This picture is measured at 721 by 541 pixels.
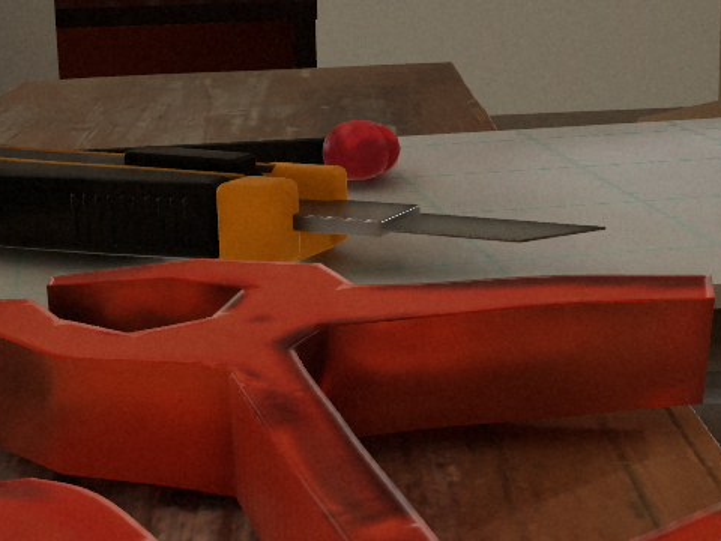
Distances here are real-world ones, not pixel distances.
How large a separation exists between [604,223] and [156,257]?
10.3 cm

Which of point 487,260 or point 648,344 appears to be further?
point 487,260

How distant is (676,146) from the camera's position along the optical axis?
0.459 meters

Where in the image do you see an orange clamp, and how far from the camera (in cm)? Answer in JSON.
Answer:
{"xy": [238, 343], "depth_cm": 23.0}

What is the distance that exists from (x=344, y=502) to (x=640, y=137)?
1.023 feet

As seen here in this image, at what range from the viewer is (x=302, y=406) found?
209mm

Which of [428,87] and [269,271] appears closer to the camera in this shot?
[269,271]

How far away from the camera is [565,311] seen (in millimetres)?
238

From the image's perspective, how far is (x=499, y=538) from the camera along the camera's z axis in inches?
8.26

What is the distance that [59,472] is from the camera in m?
0.228

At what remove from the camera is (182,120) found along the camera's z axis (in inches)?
22.41

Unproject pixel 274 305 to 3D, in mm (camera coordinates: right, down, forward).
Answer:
(-14, 6, 248)

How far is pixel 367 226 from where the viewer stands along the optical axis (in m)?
0.315

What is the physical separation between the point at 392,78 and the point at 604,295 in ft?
1.399

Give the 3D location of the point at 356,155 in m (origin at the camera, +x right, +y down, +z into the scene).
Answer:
(-0.001, -0.030, 0.410)

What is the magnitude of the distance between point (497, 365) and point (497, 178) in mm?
185

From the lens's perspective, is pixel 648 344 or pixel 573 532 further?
pixel 648 344

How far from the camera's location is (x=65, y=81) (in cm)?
69.3
